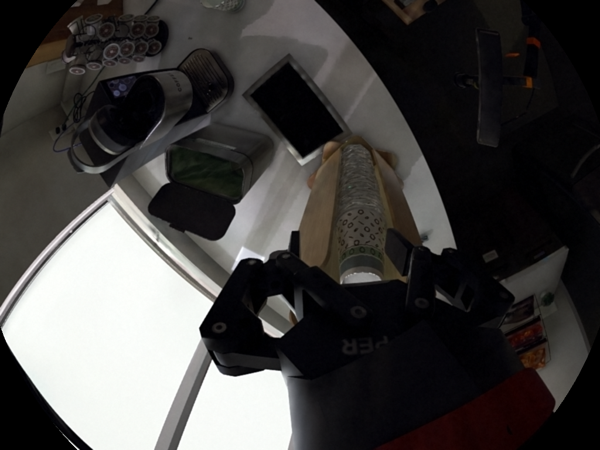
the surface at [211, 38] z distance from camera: 17.5 inches.
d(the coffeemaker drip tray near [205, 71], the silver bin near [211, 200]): 15.2 inches.
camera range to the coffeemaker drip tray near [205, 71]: 18.9 inches.
